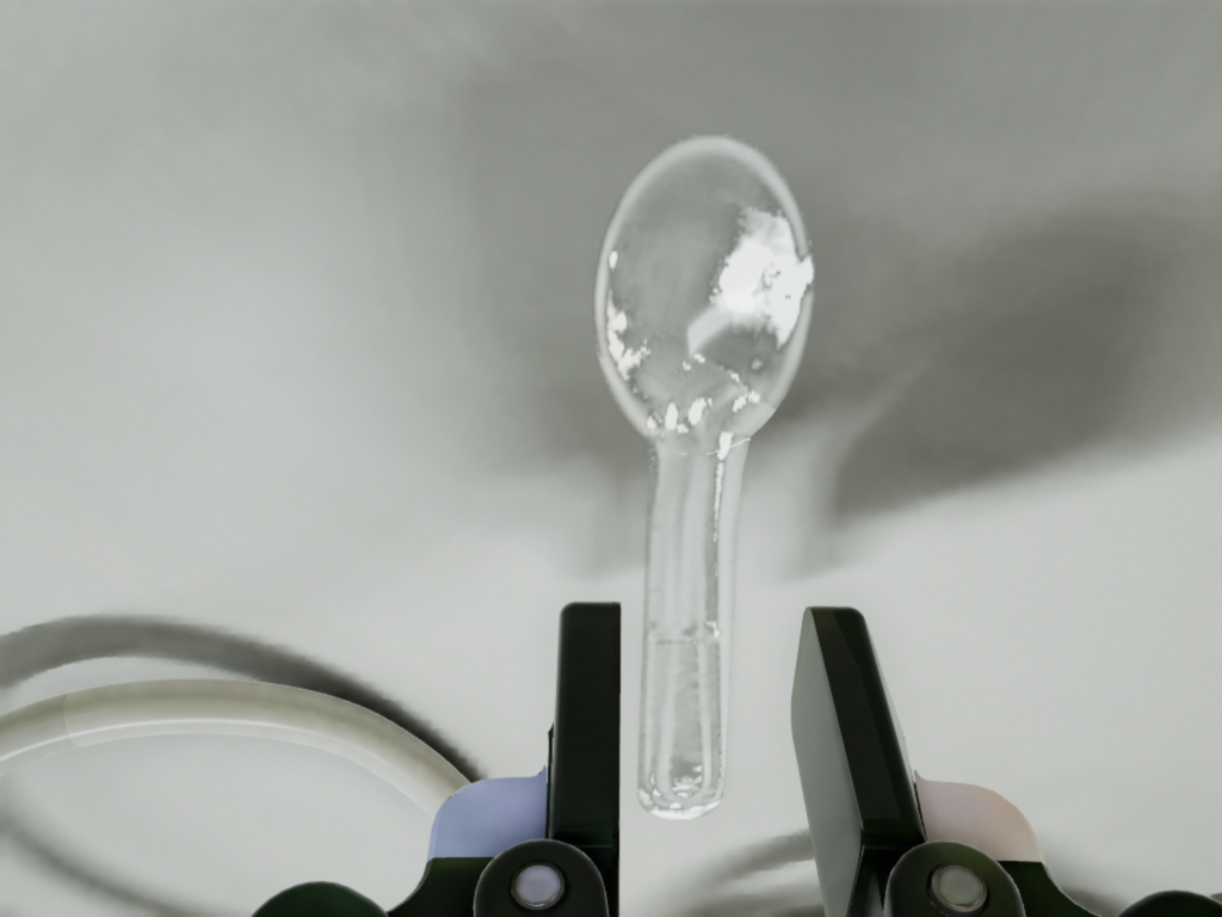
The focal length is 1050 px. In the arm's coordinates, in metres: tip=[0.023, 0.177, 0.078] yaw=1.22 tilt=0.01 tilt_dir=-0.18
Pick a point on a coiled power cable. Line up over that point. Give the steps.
Coiled power cable: pixel (423, 764)
Where the gripper would land: (696, 569)
Offset right in the picture: about -0.044 m
Offset up in the picture: about -0.037 m
Picture right, in the arm's axes = (cos(yaw), sin(yaw)) = (cos(1.22), sin(1.22)) = (0.344, 0.939)
Picture up, in the arm's axes = (-sin(yaw), cos(yaw)) = (-0.939, 0.344)
Move = offset right * picture right + offset up * picture up = -0.044 * (0.344, 0.939) + (-0.037) * (-0.939, 0.344) = (0.020, -0.054) m
Goal = tip + move = (0.023, 0.177) + (0.020, -0.054) = (0.043, 0.123) m
Length of the move = sqrt(0.020^2 + (-0.054)^2) = 0.058 m
Lined up already (within 0.02 m)? 0.058 >= 0.02, so no
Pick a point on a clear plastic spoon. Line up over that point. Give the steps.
Clear plastic spoon: pixel (691, 330)
Where the gripper would land: (696, 569)
Offset right in the picture: about -0.002 m
Offset up in the picture: about 0.039 m
Picture right, in the arm's axes = (cos(yaw), sin(yaw)) = (cos(1.22), sin(1.22)) = (0.344, 0.939)
Picture up, in the arm's axes = (-sin(yaw), cos(yaw)) = (-0.939, 0.344)
Move = offset right * picture right + offset up * picture up = -0.002 * (0.344, 0.939) + 0.039 * (-0.939, 0.344) = (-0.037, 0.012) m
Goal = tip + move = (0.023, 0.177) + (-0.037, 0.012) = (-0.014, 0.189) m
Length of the move = sqrt((-0.037)^2 + 0.012^2) = 0.039 m
Lined up already (within 0.02 m)? 0.039 >= 0.02, so no
